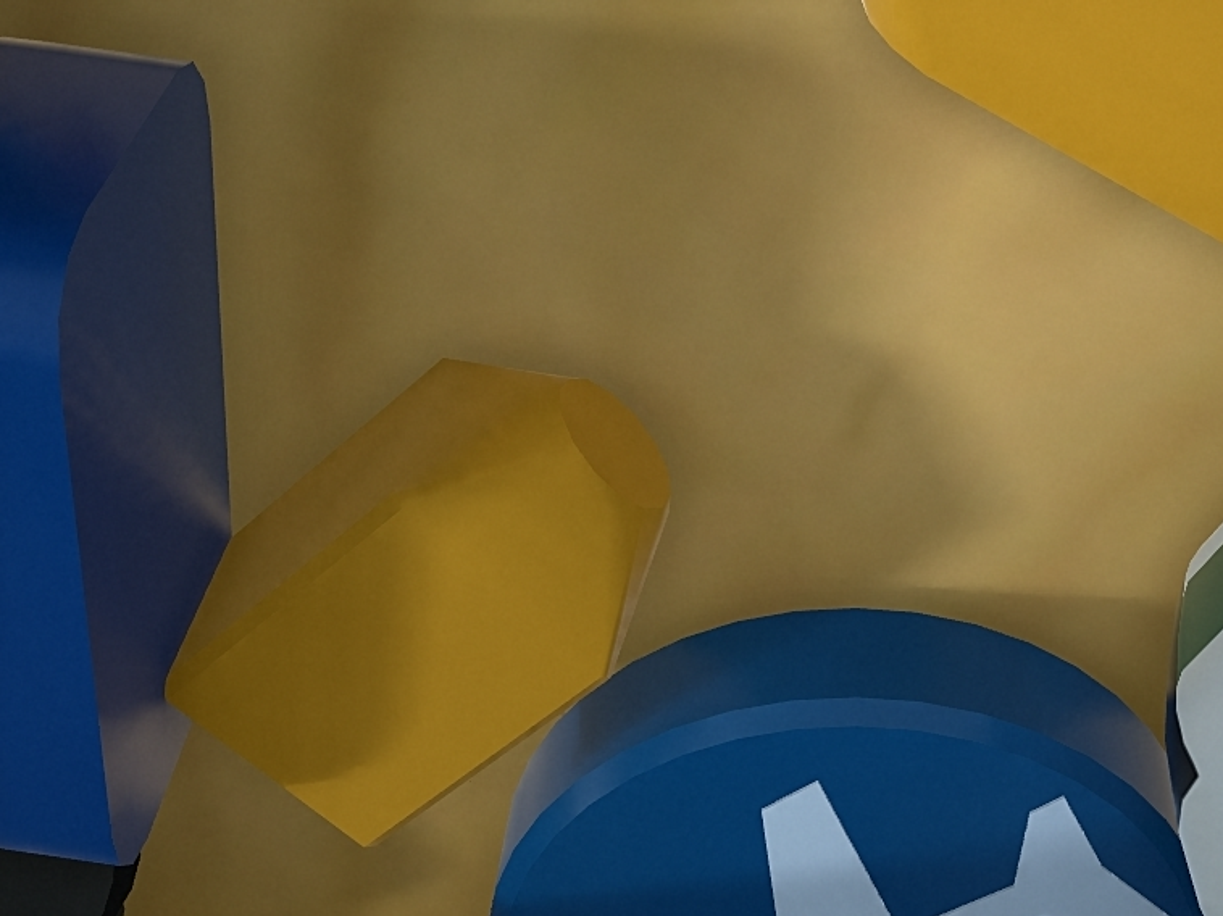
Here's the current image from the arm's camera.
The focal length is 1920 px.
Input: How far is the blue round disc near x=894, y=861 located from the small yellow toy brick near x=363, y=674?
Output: The 3D distance between the blue round disc near x=894, y=861 and the small yellow toy brick near x=363, y=674 comes to 29mm.
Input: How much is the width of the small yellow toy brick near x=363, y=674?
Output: The small yellow toy brick near x=363, y=674 has a width of 24mm.
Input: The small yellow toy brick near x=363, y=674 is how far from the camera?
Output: In this image, the depth of the small yellow toy brick near x=363, y=674 is roughly 87mm.
